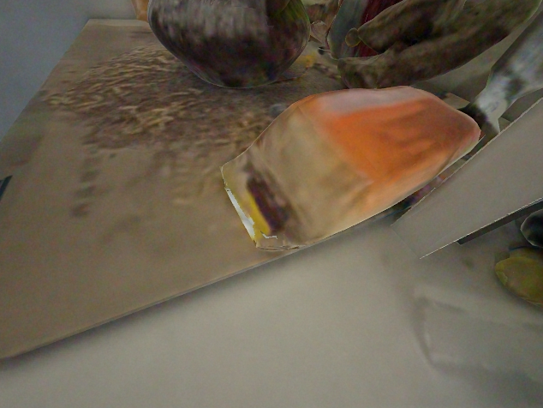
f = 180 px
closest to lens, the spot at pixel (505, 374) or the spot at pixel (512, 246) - the spot at pixel (505, 374)
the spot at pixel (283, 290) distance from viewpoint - 7.2 centimeters
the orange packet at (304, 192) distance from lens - 6.6 centimeters
